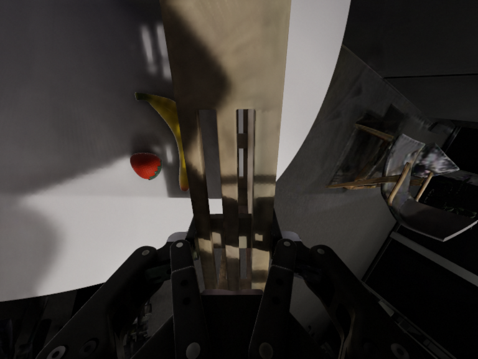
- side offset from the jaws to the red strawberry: Left by 14.3 cm
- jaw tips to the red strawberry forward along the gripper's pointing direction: 14.3 cm
